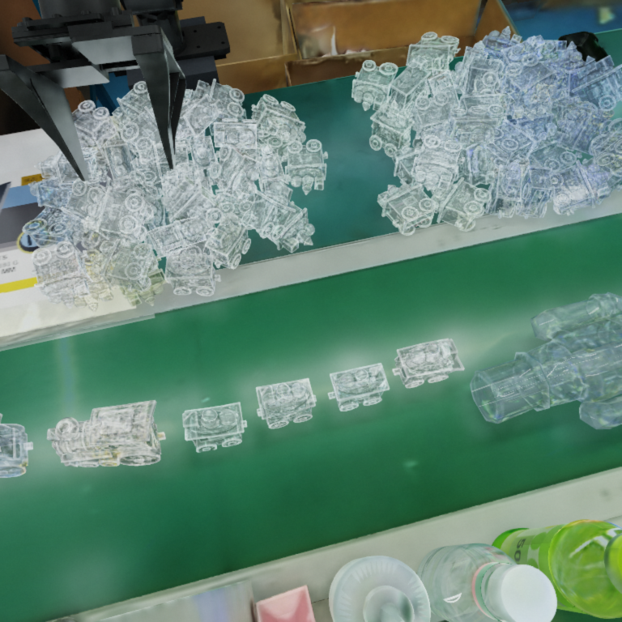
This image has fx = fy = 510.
### Check if the point at x=64, y=37 is closer to camera than the point at x=14, y=272.
Yep.

### How far does the camera sit from the wagon @ x=394, y=131? A rough figure will do. Say it as you would aloud.
Sixty-eight centimetres.

### What depth does the camera see the clear toy car @ x=527, y=78 at? A rough figure will do. Say it as you would aloud.
Sixty-six centimetres.

### The clear toy car @ x=527, y=78 is how far from the wagon @ x=394, y=131? A rough figure will do. Say it as you would aloud.
Eighteen centimetres.

### By what amount is the point at x=314, y=62 deeper than the point at x=46, y=30? A rough figure will do. Say it as you would aloud.
Seventy-eight centimetres.

### Tell me the distance from the viewpoint to the point at x=373, y=23. A rough figure will do. Say it as you would aloud.
One hundred forty-seven centimetres.

### How far off is the point at x=458, y=14 from whoever took this picture? A rough figure will do. Say it as you would aloud.
One hundred fifty centimetres.

### Give me the direct distance from the point at x=46, y=30 to the point at x=14, y=272. A rough figure will do. Say it as you would aloud.
Thirty-eight centimetres.

